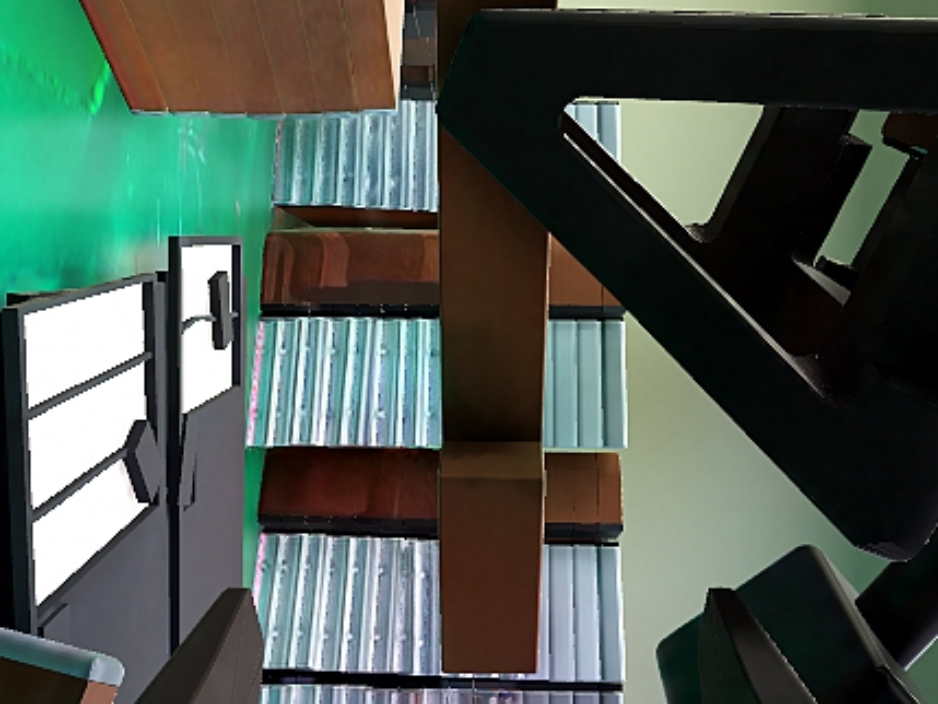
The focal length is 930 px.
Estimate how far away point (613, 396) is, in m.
0.57
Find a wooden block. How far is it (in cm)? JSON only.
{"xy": [508, 383], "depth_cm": 13.5}
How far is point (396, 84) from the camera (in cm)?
36.8
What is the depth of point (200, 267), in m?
0.42
